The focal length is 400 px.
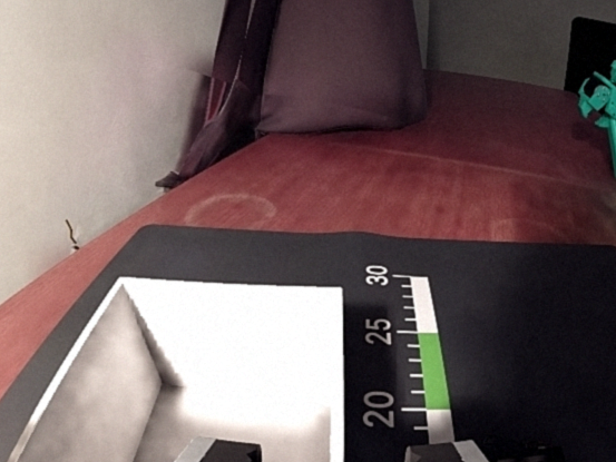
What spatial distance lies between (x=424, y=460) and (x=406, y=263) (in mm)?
195

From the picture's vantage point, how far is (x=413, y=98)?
567mm

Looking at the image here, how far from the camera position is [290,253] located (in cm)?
27.0

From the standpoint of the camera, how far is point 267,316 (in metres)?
0.143

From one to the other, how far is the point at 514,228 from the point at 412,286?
126 millimetres

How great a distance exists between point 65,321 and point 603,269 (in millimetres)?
364

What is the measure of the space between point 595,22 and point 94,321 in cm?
136.5

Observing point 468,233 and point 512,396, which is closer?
point 512,396

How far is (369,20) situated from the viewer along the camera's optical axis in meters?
0.500

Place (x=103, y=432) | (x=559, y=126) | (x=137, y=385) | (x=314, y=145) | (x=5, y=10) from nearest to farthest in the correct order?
(x=103, y=432) < (x=137, y=385) < (x=5, y=10) < (x=314, y=145) < (x=559, y=126)

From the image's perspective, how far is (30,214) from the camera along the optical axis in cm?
25.5

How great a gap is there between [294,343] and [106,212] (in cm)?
25.9

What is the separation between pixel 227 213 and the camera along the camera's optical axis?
328 mm

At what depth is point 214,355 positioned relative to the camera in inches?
6.16

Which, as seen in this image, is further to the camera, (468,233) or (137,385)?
(468,233)

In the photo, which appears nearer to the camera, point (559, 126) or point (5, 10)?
point (5, 10)

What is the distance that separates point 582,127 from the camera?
0.613m

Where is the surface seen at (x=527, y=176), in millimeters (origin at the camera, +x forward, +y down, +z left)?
(394, -59, -243)

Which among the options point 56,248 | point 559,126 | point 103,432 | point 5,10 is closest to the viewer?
point 103,432

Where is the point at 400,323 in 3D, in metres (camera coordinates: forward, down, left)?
(0.208, 0.050, -0.050)

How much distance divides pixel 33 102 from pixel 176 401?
233 millimetres

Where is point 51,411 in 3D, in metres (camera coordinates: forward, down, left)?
(0.091, 0.053, 0.074)

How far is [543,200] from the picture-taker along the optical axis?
1.118 ft
